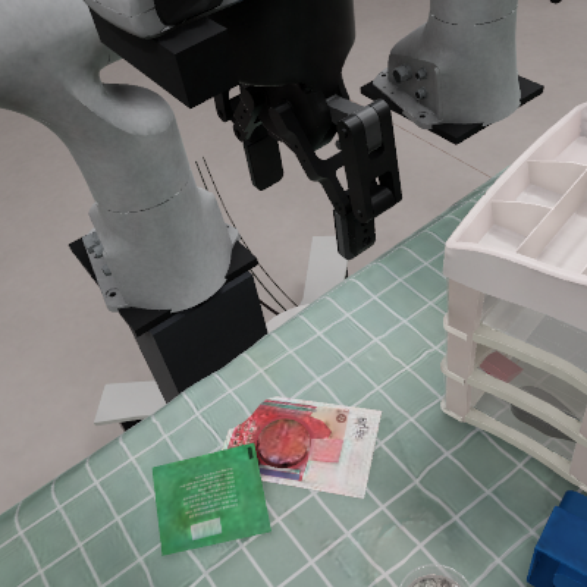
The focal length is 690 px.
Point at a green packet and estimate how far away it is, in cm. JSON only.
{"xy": [223, 498], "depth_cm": 62.2}
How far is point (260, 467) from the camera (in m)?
0.644
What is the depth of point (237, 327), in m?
0.866
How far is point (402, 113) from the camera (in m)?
1.001
